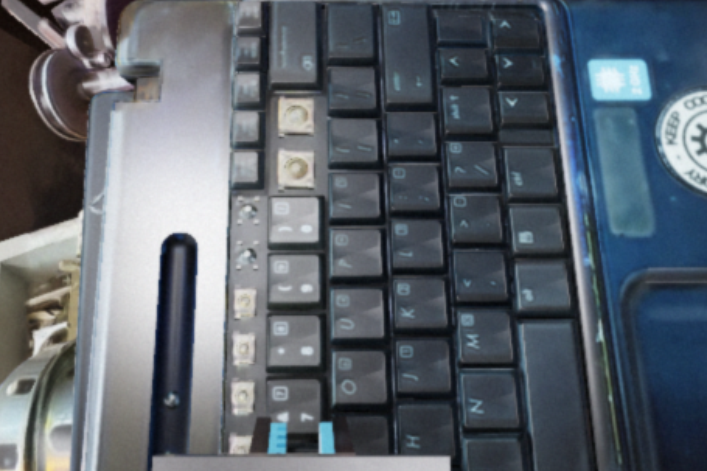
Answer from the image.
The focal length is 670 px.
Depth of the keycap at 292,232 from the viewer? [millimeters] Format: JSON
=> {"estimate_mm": 206}
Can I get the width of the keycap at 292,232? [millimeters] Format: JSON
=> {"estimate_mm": 18}
